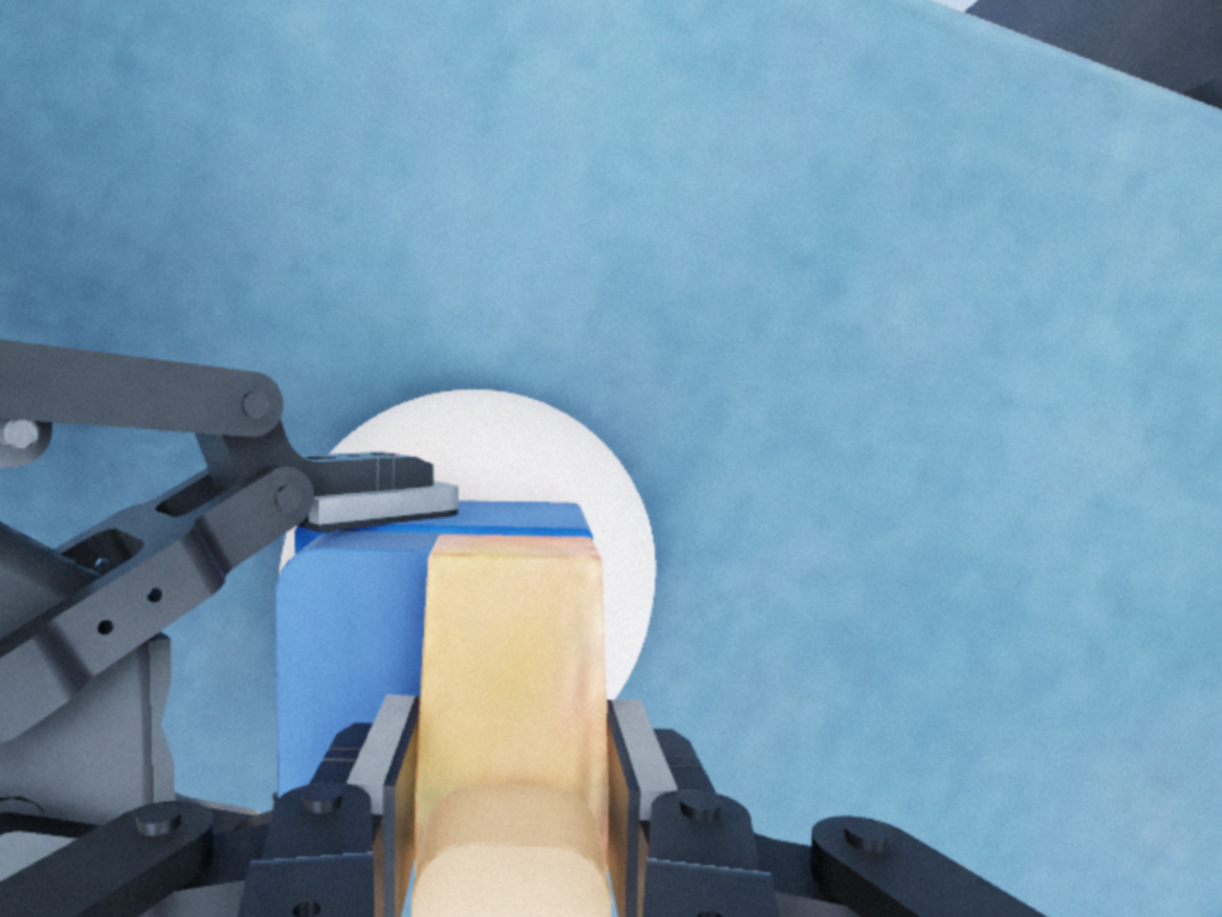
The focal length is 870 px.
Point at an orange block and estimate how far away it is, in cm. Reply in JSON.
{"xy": [535, 697], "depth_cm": 14.2}
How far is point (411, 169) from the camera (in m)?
0.261
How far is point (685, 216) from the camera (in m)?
0.261
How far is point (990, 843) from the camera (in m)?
0.280
